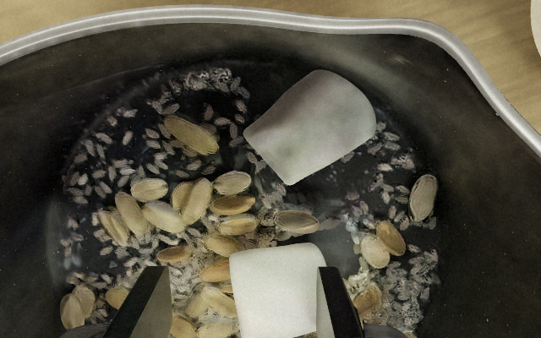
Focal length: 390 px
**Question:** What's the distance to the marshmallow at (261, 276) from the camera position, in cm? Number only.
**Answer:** 12.6

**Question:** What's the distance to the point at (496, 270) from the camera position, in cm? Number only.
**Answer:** 11.4

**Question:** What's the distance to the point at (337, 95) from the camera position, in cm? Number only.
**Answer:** 10.8

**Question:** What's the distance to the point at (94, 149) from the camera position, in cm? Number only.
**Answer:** 13.6

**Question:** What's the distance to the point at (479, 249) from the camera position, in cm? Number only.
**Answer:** 12.2

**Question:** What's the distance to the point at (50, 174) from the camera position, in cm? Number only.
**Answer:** 13.7

